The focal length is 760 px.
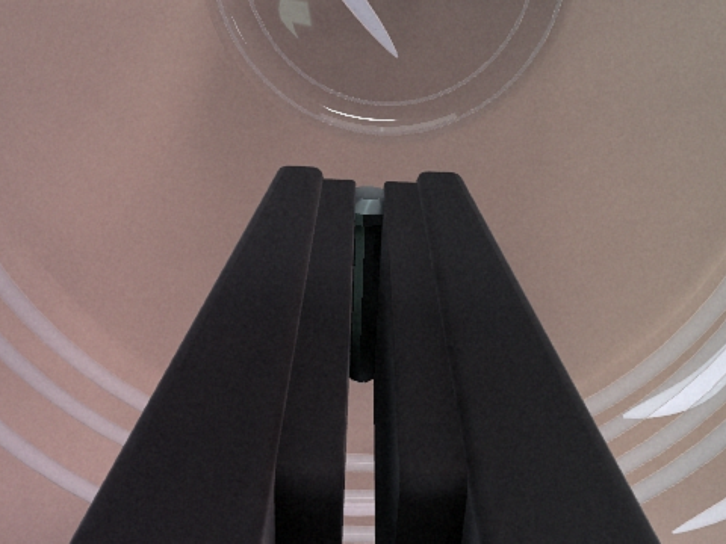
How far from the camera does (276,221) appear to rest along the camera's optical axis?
0.189 ft

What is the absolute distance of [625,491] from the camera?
0.032 meters

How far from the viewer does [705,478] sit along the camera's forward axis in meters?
0.242

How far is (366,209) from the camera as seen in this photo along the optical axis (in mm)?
67

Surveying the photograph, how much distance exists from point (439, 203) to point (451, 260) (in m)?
0.011

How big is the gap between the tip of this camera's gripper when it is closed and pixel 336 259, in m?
0.022

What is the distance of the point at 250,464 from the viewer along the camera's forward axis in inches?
1.29

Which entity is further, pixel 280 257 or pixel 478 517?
pixel 280 257

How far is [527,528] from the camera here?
3.0cm

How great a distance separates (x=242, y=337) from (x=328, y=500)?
1.2cm

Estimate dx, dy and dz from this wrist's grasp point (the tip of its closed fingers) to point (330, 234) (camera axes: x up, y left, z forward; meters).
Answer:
(0.004, 0.003, -0.018)

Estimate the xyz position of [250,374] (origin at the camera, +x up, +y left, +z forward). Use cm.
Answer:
(-0.5, 0.6, 3.9)

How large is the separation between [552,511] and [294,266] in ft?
0.083

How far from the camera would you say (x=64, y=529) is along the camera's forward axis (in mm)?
269

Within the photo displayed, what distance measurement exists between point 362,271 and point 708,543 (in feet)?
0.778

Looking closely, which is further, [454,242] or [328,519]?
[454,242]

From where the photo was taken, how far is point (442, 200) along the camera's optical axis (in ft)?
0.207

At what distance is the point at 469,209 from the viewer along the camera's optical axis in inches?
2.42

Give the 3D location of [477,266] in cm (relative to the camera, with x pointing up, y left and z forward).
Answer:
(0.0, -0.8, 5.2)

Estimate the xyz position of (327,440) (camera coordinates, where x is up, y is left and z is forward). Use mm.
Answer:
(-8, 2, 36)
